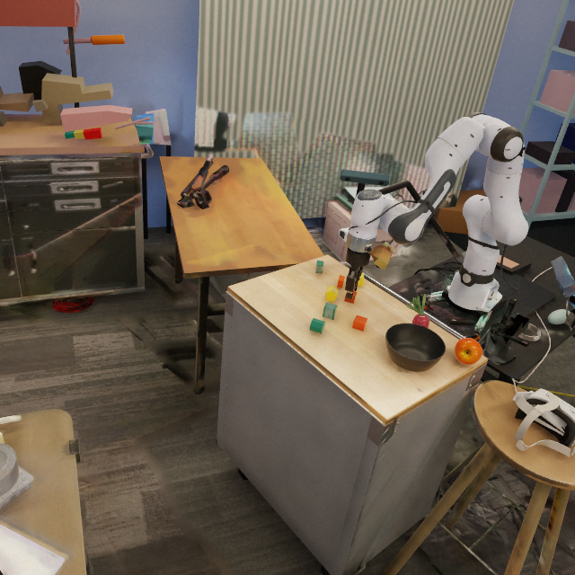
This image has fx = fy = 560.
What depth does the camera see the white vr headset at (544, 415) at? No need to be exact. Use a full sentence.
The z-distance from the camera to the white vr headset at (544, 415) is 1.6 m.
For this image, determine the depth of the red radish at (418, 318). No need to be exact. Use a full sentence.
The red radish at (418, 318) lies at roughly 1.7 m from the camera.
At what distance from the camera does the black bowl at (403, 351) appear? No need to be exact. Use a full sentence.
The scene depth at the black bowl at (403, 351) is 1.6 m.
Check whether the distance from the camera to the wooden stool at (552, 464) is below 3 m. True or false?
True
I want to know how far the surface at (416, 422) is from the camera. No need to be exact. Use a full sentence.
Along the camera's viewing axis, the surface at (416, 422) is 1.5 m out.
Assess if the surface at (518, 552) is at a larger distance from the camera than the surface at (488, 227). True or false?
False
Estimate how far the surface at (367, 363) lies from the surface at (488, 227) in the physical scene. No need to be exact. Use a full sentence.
As the crow flies, the surface at (488, 227) to the surface at (367, 363) is 0.7 m.
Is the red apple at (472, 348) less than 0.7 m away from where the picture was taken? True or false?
False
